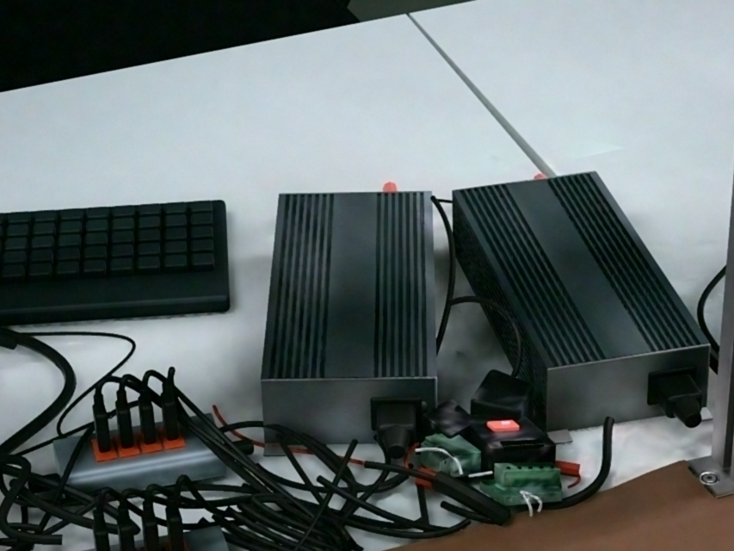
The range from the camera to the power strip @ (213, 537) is 4.0 ft.
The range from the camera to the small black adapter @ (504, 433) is 4.3 ft.
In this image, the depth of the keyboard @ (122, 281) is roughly 4.9 ft.
